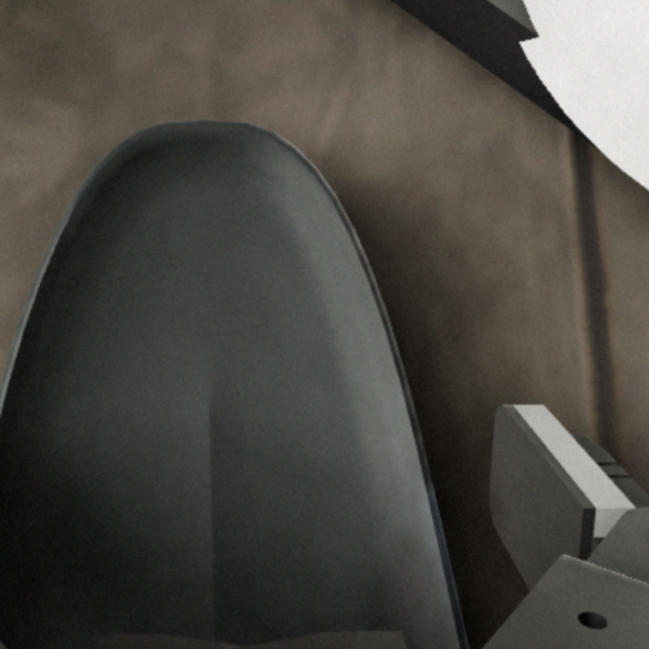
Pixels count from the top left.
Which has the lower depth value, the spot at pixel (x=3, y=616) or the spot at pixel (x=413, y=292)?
the spot at pixel (x=3, y=616)

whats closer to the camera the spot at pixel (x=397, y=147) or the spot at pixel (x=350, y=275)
the spot at pixel (x=350, y=275)

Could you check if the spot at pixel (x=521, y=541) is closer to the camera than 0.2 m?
yep

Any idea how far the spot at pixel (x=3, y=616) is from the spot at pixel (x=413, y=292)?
0.097 m

